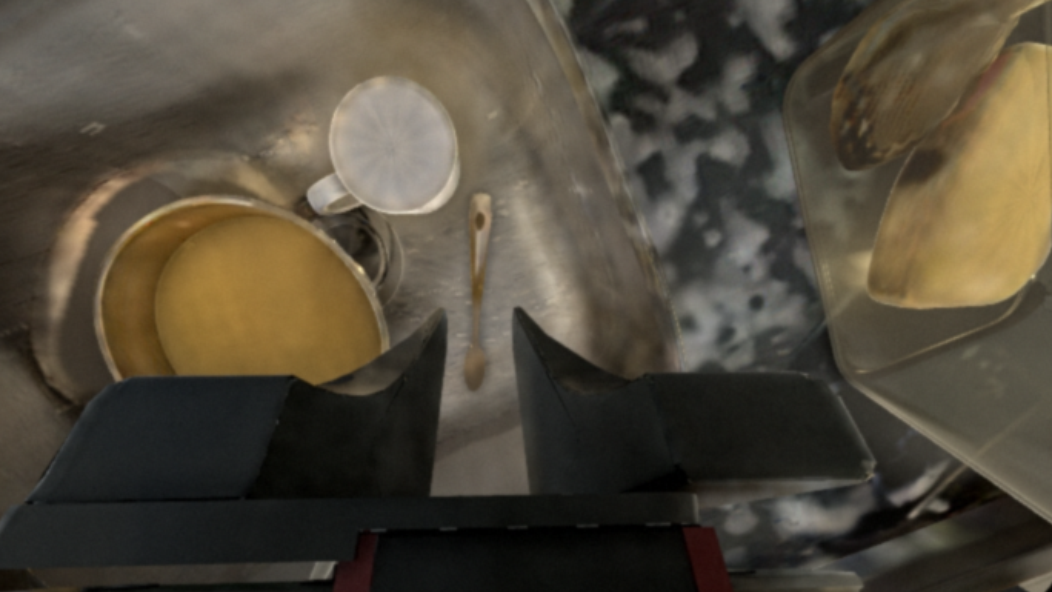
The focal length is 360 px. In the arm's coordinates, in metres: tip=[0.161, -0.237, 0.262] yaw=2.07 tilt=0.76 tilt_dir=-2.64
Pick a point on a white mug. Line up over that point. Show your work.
White mug: pixel (400, 162)
Spot straight below the gripper: (482, 262)
Offset right in the picture: about -0.052 m
Offset up in the picture: about 0.072 m
Picture right, in the arm's axes = (cos(yaw), sin(yaw)) = (cos(2.07), sin(2.07)) = (-0.479, 0.878)
Picture up, in the arm's axes = (-sin(yaw), cos(yaw)) = (-0.878, -0.479)
Move = offset right * picture right + offset up * picture up = -0.052 * (-0.479, 0.878) + 0.072 * (-0.878, -0.479) = (-0.038, -0.080) m
New position = tip + move = (0.161, -0.237) + (-0.038, -0.080) = (0.123, -0.317) m
Distance to move = sqrt((-0.038)^2 + (-0.080)^2) = 0.089 m
Lined up before moving (within 0.02 m)? 0.089 >= 0.02, so no
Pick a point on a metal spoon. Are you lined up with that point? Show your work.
Metal spoon: pixel (483, 214)
Spot straight below the gripper: (482, 262)
Offset right in the picture: about 0.001 m
Offset up in the picture: about 0.042 m
Picture right, in the arm's axes = (cos(yaw), sin(yaw)) = (cos(2.07), sin(2.07)) = (-0.479, 0.878)
Picture up, in the arm's axes = (-sin(yaw), cos(yaw)) = (-0.878, -0.479)
Move = offset right * picture right + offset up * picture up = 0.001 * (-0.479, 0.878) + 0.042 * (-0.878, -0.479) = (-0.037, -0.019) m
New position = tip + move = (0.161, -0.237) + (-0.037, -0.019) = (0.124, -0.256) m
Distance to move = sqrt((-0.037)^2 + (-0.019)^2) = 0.042 m
Lined up (within 0.02 m)? 0.042 >= 0.02, so no
